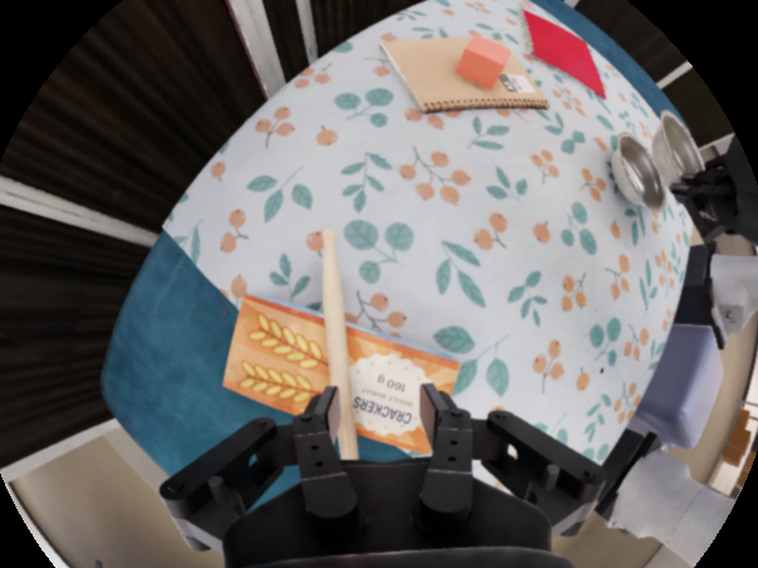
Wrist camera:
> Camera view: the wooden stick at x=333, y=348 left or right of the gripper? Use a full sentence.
Relative to the gripper, the wooden stick is on the left.
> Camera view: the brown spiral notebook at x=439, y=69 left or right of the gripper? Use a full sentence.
Relative to the gripper, the brown spiral notebook at x=439, y=69 is on the right.
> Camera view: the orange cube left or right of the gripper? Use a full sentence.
Relative to the gripper, the orange cube is on the right.
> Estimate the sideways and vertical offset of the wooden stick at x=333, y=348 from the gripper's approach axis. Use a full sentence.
To line the gripper up with the wooden stick at x=333, y=348 in its own frame, it should move 33 mm to the left and 16 mm up.
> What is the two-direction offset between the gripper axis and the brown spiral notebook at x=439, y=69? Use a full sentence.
Aligning the claw with the brown spiral notebook at x=439, y=69 in the gripper's own frame takes 82 mm to the right and 351 mm up.
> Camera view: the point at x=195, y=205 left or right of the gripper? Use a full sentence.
Relative to the gripper, the point at x=195, y=205 is on the left.
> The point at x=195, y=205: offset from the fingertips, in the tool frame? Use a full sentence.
The TCP reaches the point at x=195, y=205 after a tool-frame translation of 209 mm to the left, 162 mm up and 134 mm forward.
